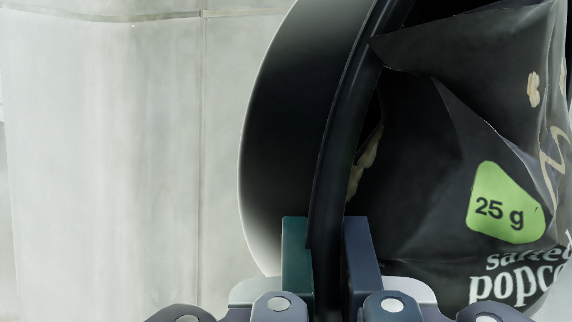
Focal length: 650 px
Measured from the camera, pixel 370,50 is 6 inches away.
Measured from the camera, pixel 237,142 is 12 inches away.
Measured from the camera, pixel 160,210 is 11 inches away.
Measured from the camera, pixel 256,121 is 8 inches away.
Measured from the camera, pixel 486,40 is 6 inches away.
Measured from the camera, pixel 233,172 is 12 inches away.
